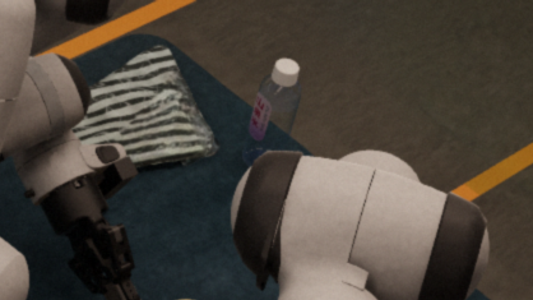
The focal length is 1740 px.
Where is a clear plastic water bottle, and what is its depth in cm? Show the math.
Pixel: (276, 121)
Opposite edges: (251, 117), (291, 129)
Span in pixels = sqrt((291 - 251)**2 + (129 - 117)**2) = 42 px
Real span ~ 5.8 cm
Distance = focal length * real span / span in pixels = 1740 * 5.8 / 42 = 240.3 cm
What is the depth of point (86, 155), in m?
2.150
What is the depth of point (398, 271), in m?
1.430
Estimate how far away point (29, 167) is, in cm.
213.7
